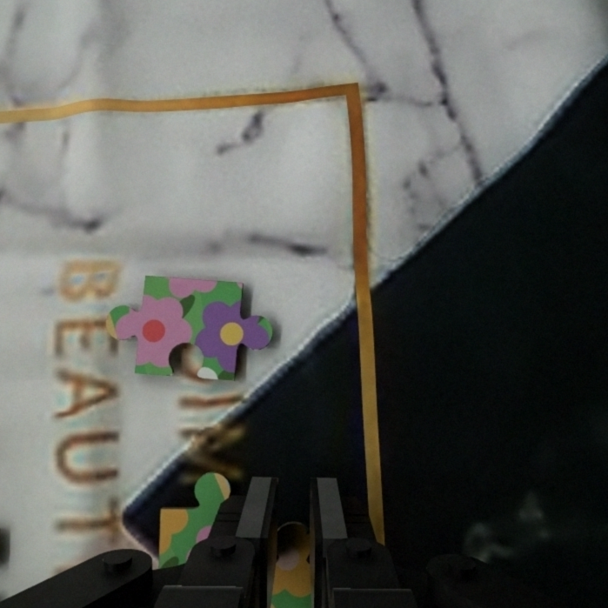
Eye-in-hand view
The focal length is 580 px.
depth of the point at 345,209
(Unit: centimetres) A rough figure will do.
18 cm.

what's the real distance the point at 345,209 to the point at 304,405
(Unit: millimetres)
62 mm.

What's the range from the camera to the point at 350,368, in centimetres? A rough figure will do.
18 cm.

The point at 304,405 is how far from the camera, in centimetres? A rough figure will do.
18 cm.

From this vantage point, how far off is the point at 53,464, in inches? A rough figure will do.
7 in.

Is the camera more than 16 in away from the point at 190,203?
No.

